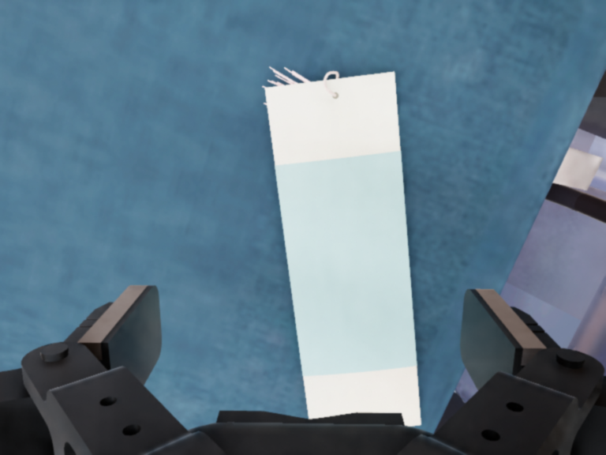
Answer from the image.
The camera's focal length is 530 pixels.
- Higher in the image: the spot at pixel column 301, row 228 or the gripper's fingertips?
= the spot at pixel column 301, row 228
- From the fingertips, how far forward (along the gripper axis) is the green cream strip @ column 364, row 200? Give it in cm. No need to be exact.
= 14
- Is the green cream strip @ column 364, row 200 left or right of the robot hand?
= right
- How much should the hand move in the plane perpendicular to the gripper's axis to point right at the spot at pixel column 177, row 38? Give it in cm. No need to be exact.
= left by 7, up by 9
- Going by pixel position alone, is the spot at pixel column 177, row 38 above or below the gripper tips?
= above
